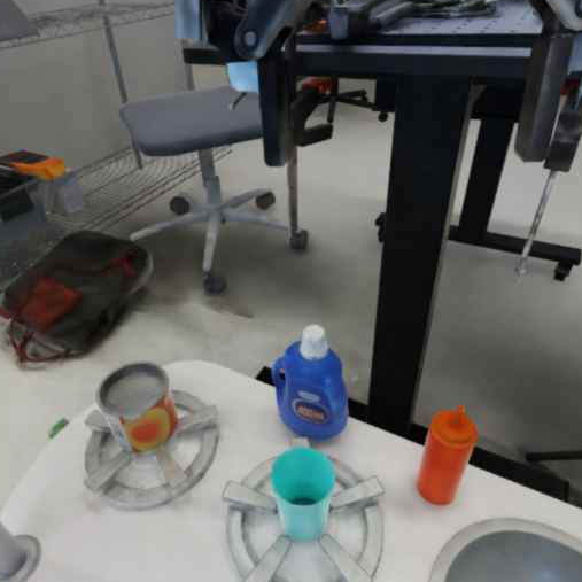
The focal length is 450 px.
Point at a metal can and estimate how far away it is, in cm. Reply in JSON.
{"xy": [140, 433], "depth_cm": 40.8}
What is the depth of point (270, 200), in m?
1.803
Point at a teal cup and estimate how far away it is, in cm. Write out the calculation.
Location: (308, 481)
Edge pixels: (276, 501), (333, 486)
Size in the image = √((333 - 276)² + (501 - 486)²) = 59 px
Actual size ≈ 4.7 cm
Distance from the camera = focal length × actual size / size in the image = 450 × 4.7 / 59 = 35.8 cm
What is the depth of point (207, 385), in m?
0.519
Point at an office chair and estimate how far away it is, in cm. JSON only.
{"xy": [172, 125], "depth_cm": 122.1}
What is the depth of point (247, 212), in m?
1.550
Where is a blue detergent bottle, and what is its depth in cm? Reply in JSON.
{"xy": [321, 390], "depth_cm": 40.3}
